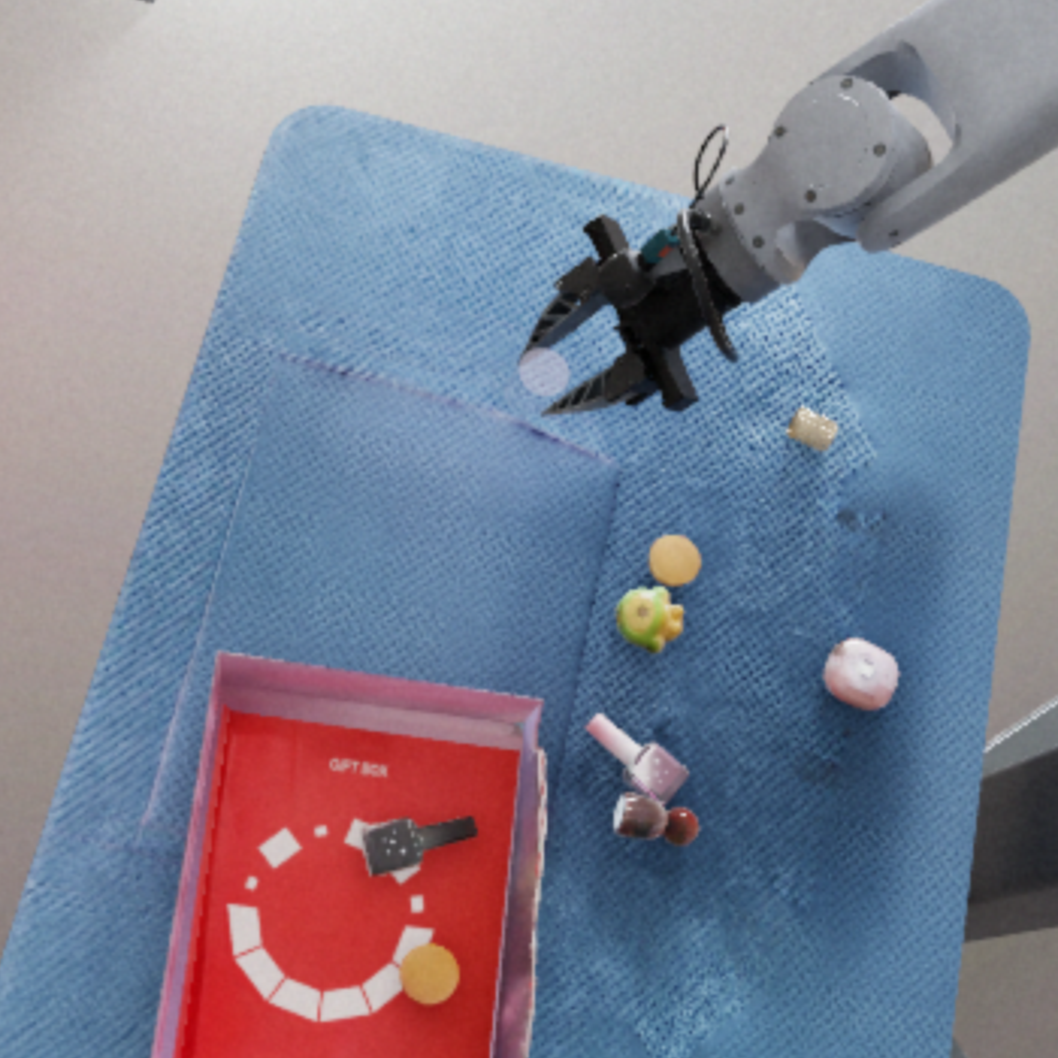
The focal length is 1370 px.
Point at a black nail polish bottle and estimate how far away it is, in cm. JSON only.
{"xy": [403, 841], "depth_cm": 93.6}
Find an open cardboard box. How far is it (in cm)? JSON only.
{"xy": [509, 1053], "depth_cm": 90.7}
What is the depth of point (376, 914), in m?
0.940
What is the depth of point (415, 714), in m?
0.985
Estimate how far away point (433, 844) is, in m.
0.943
